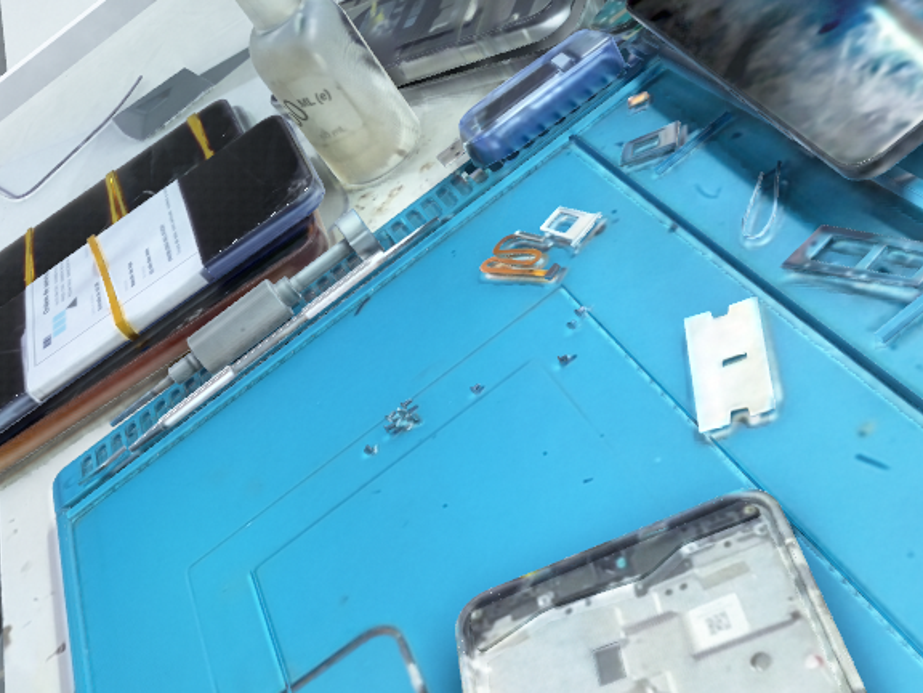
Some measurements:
Let me know the length of the blue rounded box located at (503, 132). Give it in inches. Tell me briefly. Around 2.8 inches, longest side.
Which of these is closer to the viewer: the blue rounded box located at (503, 132) or the razor blade located at (728, 337)? Answer in a sentence. The razor blade is the nearer one.
Which is closer to where the photo was taken from, the translucent bottle or the long grey card tray located at (813, 241)? Answer in a sentence. The long grey card tray is nearer.
